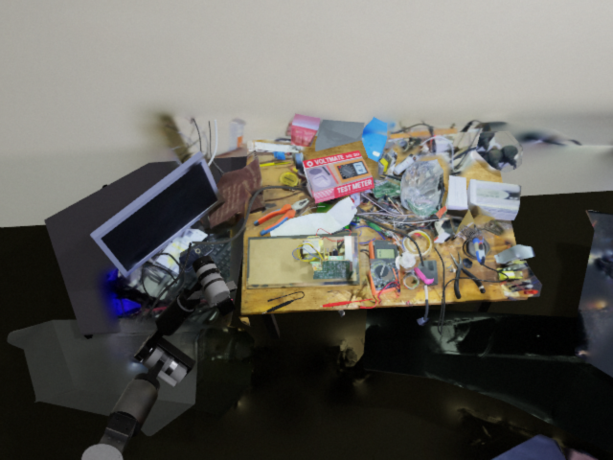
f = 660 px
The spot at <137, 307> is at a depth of 2.22 meters.
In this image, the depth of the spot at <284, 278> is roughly 2.10 meters.
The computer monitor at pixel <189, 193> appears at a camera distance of 2.12 meters.
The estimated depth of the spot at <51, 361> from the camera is 2.27 meters.
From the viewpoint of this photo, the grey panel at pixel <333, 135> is 2.24 meters away.
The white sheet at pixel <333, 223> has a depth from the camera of 2.18 meters.
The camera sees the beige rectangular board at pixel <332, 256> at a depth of 1.99 meters.
